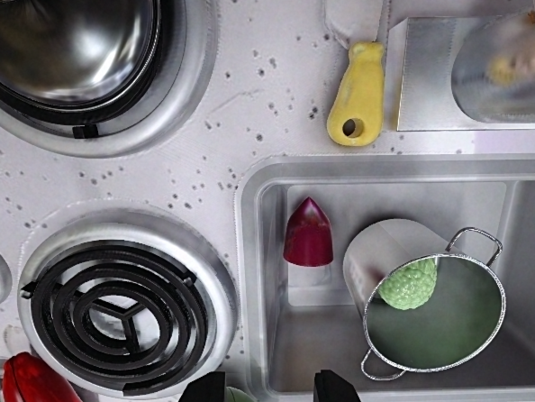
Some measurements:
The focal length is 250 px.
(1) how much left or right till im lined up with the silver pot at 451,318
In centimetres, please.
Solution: I'd say 14.1 cm to the right.
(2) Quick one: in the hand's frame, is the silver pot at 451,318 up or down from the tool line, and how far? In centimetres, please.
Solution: Shift 6.3 cm down.
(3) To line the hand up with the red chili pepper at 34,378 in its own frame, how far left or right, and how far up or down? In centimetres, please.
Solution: Aligning the claw with the red chili pepper at 34,378 in gripper coordinates takes 14.9 cm to the left and 6.5 cm down.
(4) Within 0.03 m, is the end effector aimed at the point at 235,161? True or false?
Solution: False
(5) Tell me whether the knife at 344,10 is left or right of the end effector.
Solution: Should be right.
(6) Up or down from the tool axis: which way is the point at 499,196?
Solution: To aim directly at the point at 499,196, the end effector must shift, in its own frame, up.
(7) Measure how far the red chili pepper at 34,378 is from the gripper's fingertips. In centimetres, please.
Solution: The gap is 17.0 cm.
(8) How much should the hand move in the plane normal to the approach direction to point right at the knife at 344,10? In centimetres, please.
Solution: Shift 3.4 cm to the right and 14.1 cm up.
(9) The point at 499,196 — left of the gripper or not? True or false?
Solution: False
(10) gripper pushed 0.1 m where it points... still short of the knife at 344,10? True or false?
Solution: False
